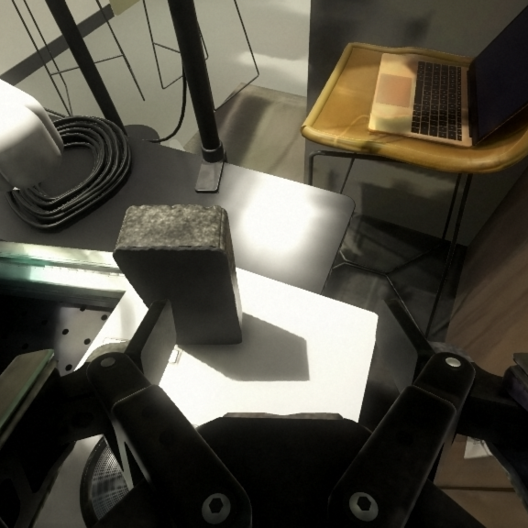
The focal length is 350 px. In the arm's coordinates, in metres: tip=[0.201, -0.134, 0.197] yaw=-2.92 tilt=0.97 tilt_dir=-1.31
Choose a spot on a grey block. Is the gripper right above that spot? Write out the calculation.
Grey block: at (210, 306)
Spot straight below the gripper: (278, 368)
Gap right in the image ≈ -0.038 m
Gap up in the image ≈ 0.017 m
Image right, in the arm's axes = (cos(yaw), sin(yaw)) = (cos(-2.92), sin(-2.92)) = (-0.976, -0.220)
Image up, in the arm's axes = (-sin(yaw), cos(yaw)) = (0.220, -0.976)
Move = gap right × image right + gap up × image up = -0.038 × (-0.976, -0.220) + 0.017 × (0.220, -0.976) = (0.041, -0.008) m
Goal = tip + move = (0.201, -0.134) + (0.041, -0.008) = (0.242, -0.142) m
Distance to move = √(0.041² + (-0.008)²) = 0.042 m
Lined up (within 0.02 m)? 0.042 ≥ 0.02, so no
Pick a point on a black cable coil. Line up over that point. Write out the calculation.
Black cable coil: at (80, 195)
Spot straight below the gripper: (278, 368)
Gap right in the image ≈ -0.230 m
Gap up in the image ≈ 0.214 m
Image right, in the arm's axes = (cos(yaw), sin(yaw)) = (cos(-2.92), sin(-2.92)) = (-0.976, -0.220)
Image up, in the arm's axes = (-sin(yaw), cos(yaw)) = (0.220, -0.976)
Move = gap right × image right + gap up × image up = -0.230 × (-0.976, -0.220) + 0.214 × (0.220, -0.976) = (0.272, -0.158) m
Goal = tip + move = (0.201, -0.134) + (0.272, -0.158) = (0.473, -0.292) m
Distance to move = √(0.272² + (-0.158)²) = 0.315 m
Lined up before moving (within 0.02 m)? 0.315 ≥ 0.02, so no
